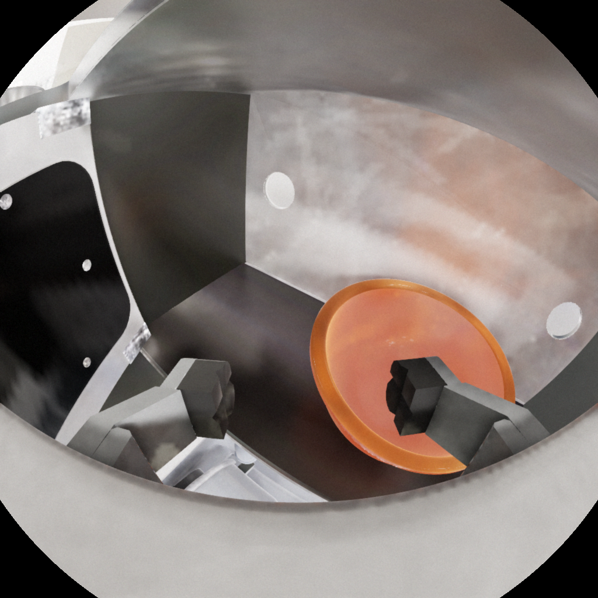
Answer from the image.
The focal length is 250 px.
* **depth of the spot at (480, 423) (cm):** 4.3
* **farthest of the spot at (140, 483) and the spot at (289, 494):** spot at (289, 494)
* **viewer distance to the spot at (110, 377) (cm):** 11.3
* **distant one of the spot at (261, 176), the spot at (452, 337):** spot at (261, 176)
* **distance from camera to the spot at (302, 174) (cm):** 15.5
